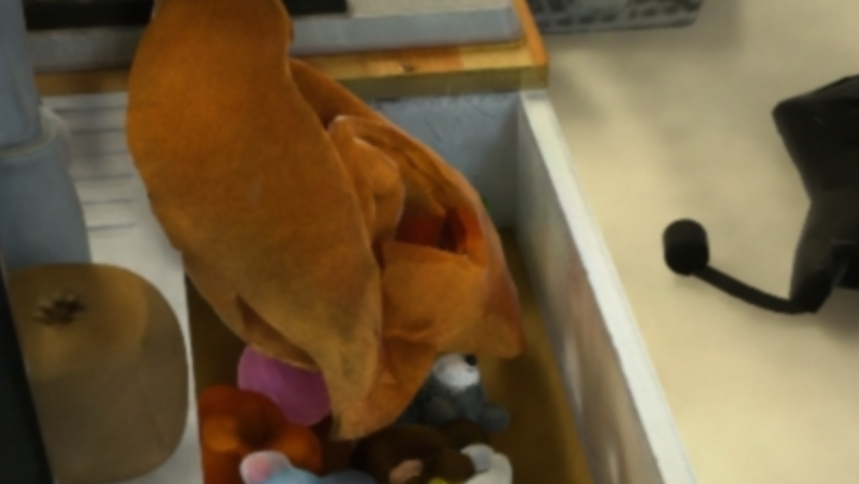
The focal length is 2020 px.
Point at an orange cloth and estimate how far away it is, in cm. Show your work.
Position in the image: (264, 174)
Edges: (145, 30), (436, 352)
Size in pixels = √((436 − 145)² + (352 − 30)²) = 434 px
True size ≈ 17.1 cm
Depth = focal length × true size ÷ size in pixels = 2020 × 17.1 ÷ 434 = 79.6 cm
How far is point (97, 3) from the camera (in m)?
0.85
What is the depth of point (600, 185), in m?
1.89
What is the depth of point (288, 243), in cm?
73.1
